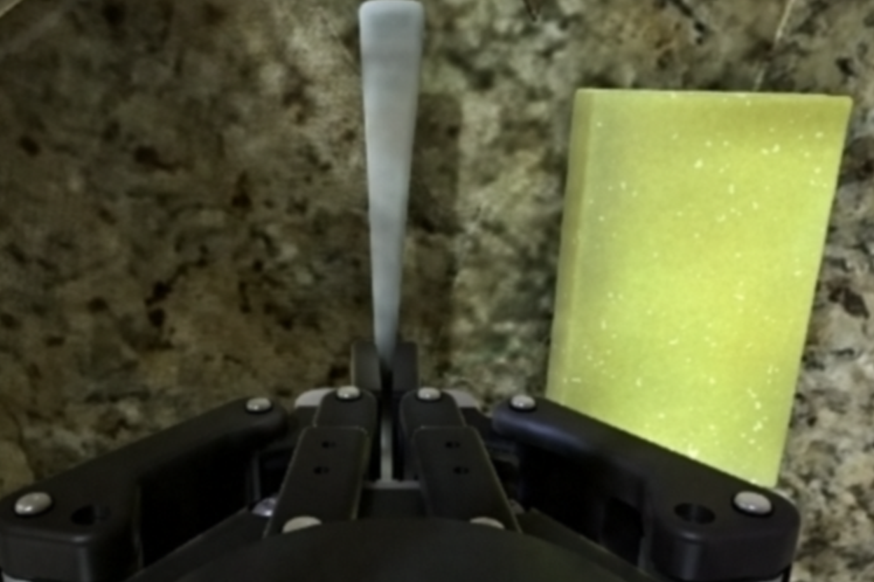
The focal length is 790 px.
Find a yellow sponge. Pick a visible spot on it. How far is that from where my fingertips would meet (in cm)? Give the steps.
Where the fingertips would meet: at (384, 376), depth ≈ 21.1 cm
Yellow sponge: at (705, 208), depth ≈ 21.2 cm
Ahead = object depth - fingertip depth = 21.2 - 21.1 = 0.1 cm
Right of the fingertips ≈ 8.6 cm
Down from the fingertips ≈ -4.5 cm
Distance = sqrt(ahead^2 + right^2 + down^2) = sqrt(0.1^2 + 8.6^2 + (-4.5)^2) = 9.7 cm
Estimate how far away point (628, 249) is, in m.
0.215
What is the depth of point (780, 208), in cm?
21.2
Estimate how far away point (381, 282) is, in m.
0.199
